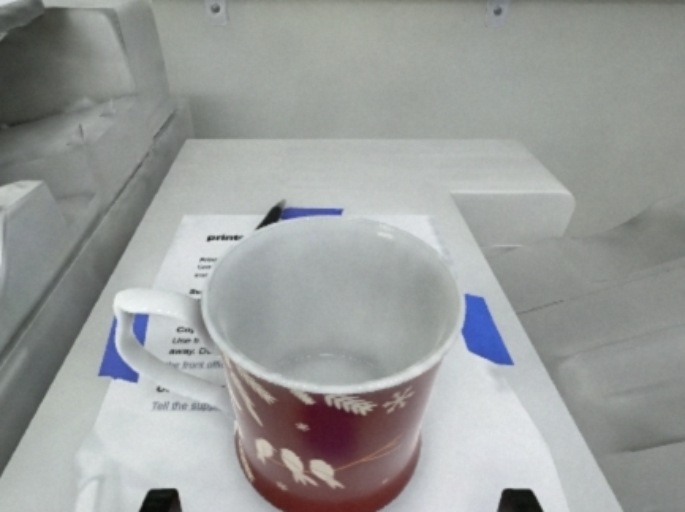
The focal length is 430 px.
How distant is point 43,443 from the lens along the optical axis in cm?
19.0

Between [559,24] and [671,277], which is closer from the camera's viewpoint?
[671,277]

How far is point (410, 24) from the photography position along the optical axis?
2.074ft

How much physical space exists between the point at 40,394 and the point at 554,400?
0.290 metres

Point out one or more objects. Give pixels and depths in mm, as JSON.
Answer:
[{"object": "red mug", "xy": [312, 315], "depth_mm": 214}]

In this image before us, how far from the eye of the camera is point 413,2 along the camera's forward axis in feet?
2.024

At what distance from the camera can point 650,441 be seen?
282 mm

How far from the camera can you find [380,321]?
0.207 m

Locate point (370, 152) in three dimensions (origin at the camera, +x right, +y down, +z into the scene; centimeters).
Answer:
(2.8, -11.2, 48.1)

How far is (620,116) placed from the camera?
738mm

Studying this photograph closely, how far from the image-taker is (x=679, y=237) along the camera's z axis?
39.7 centimetres

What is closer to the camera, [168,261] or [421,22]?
[168,261]

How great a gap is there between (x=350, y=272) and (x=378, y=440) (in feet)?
0.261

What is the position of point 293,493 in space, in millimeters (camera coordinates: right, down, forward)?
(-21, 96, 164)

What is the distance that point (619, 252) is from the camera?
423mm

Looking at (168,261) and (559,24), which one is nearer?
(168,261)

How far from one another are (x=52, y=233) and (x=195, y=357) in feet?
0.409

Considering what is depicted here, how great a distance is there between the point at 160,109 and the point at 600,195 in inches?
29.98
